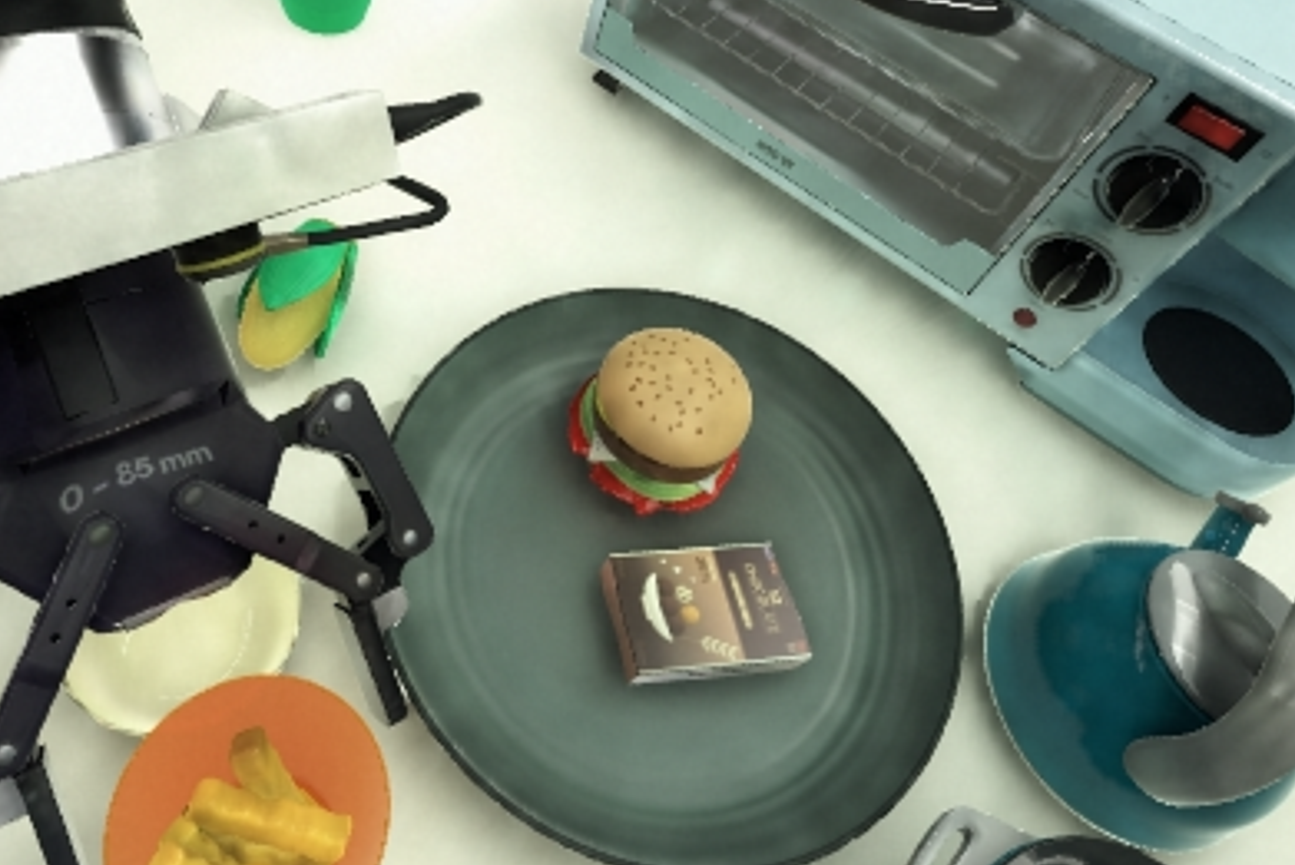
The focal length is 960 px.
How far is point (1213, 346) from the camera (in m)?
0.505
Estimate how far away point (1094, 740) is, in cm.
36.9
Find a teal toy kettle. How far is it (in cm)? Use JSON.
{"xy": [1091, 691], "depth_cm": 37.1}
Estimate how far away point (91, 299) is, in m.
0.248
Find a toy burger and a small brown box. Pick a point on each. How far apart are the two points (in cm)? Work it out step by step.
Toy burger: at (624, 429), depth ≈ 39.1 cm
Small brown box: at (690, 608), depth ≈ 38.5 cm
Gap across the image ≈ 7.6 cm
Depth gap = 39.1 - 38.5 = 0.6 cm
Total distance = sqrt(gap across the image^2 + depth gap^2) = sqrt(7.6^2 + 0.6^2) = 7.6 cm
